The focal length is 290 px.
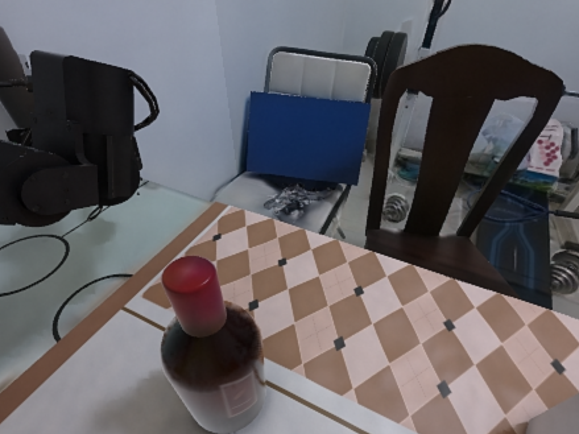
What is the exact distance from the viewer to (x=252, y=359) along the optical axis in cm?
21.8

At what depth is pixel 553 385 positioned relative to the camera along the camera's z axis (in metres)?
0.312

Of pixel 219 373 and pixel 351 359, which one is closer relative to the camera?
pixel 219 373

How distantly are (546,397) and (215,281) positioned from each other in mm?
383

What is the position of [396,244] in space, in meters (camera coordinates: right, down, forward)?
(0.350, 0.093, 0.935)

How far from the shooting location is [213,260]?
0.450 m

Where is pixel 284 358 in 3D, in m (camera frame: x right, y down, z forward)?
(-0.005, 0.166, 0.337)

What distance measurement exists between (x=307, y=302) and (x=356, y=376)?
108mm

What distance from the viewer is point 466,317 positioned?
377 mm

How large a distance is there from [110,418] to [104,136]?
27.4 centimetres

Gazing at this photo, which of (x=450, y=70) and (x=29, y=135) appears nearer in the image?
(x=29, y=135)

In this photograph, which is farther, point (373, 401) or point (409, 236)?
point (409, 236)

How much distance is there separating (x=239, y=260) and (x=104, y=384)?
213mm

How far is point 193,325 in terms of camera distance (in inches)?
7.32

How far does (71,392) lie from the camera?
312mm

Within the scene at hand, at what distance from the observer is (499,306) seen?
0.385m

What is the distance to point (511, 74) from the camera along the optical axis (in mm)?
712

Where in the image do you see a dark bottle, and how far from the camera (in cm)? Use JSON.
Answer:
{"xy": [222, 363], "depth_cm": 20.2}
